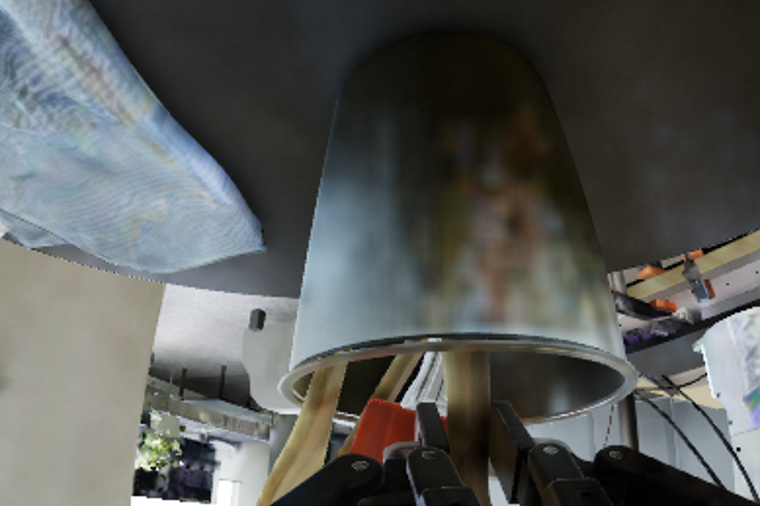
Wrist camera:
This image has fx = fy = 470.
Q1. Compute the up-down displacement of the blue grey cloth seen at (8, 38) from the gripper's pointing axis in the gripper frame.
A) 18.0 cm down B) 18.0 cm up
A1. B

Q2. By how much should the gripper move forward to bring its tips level with the blue grey cloth seen at (8, 38)?
A) 1.4 cm B) 2.9 cm C) 0.6 cm D) 6.2 cm
A2. B

Q3. What lateral offset separates the blue grey cloth seen at (8, 38) from the gripper's fingertips?
A) 22.4 cm left B) 22.4 cm right
A3. A

